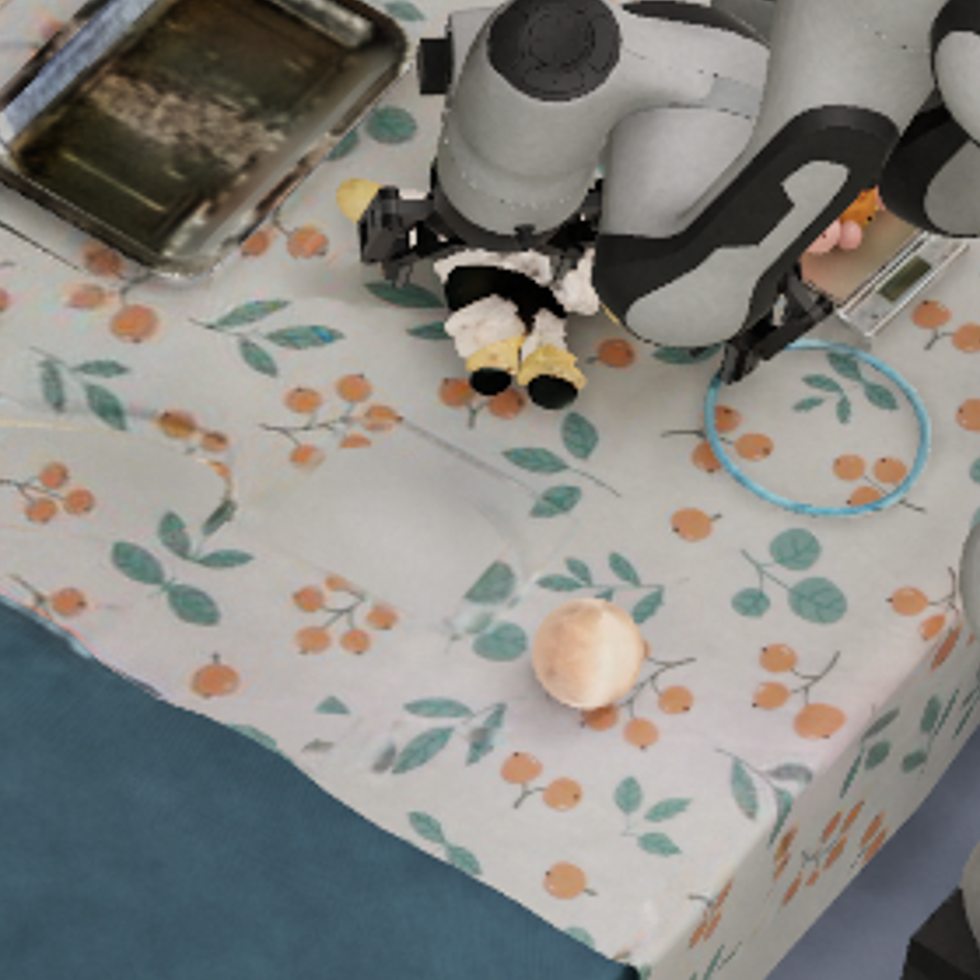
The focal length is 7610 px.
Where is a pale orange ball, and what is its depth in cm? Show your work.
Location: (589, 631)
Endpoints: (532, 652), (643, 652)
Size in pixels = 643 − 532 = 111 px
True size ≈ 6.3 cm
Distance from the camera = focal length × true size ÷ size in pixels = 7610 × 6.3 ÷ 111 = 431.9 cm
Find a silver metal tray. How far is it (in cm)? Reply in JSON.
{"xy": [183, 54], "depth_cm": 461.5}
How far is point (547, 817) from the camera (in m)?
4.27
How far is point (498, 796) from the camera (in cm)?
427.9
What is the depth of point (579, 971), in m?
4.21
